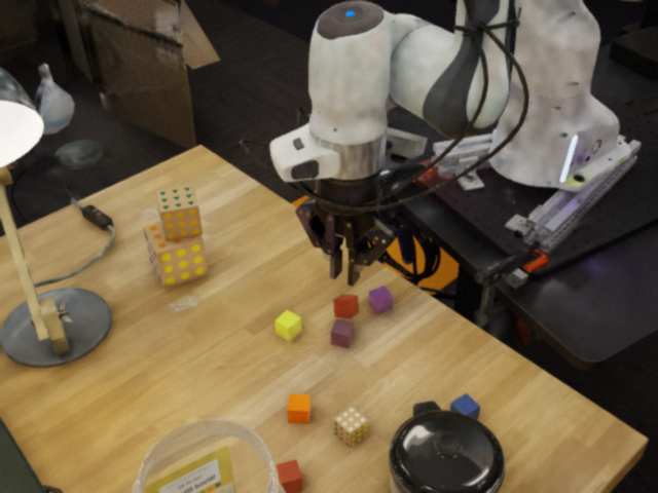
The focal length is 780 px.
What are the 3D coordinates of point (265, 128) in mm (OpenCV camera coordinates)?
(-234, -436, 2901)

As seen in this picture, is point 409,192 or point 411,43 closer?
point 411,43

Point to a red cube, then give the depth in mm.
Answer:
(343,303), 1054 mm

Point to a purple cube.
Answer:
(380, 295)

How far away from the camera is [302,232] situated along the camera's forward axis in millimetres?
1245

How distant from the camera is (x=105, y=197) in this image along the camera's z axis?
4.348 feet

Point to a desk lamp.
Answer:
(46, 323)

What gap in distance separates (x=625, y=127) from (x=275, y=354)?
29.44 inches

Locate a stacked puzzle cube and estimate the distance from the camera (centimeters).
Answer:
(179, 254), 112.3 centimeters

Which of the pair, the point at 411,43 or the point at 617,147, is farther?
the point at 617,147

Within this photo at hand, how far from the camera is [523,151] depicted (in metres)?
1.133

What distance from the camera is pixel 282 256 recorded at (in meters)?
1.202

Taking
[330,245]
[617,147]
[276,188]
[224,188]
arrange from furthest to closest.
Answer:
1. [276,188]
2. [224,188]
3. [617,147]
4. [330,245]

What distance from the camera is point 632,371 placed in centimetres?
197.9

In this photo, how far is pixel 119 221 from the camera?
127.5 centimetres

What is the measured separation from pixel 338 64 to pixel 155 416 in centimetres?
48.7

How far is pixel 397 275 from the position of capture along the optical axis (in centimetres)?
116.4

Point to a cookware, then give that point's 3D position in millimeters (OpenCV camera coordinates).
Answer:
(452, 455), at (131, 222, 831)

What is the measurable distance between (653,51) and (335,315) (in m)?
0.889

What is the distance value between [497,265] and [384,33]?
388 mm

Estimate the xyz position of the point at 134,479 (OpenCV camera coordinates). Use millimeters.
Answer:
(-224, 268, 902)

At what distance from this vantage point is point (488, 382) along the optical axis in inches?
39.55

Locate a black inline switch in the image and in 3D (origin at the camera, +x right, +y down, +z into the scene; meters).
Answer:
(93, 217), at (-0.378, -0.047, 1.257)
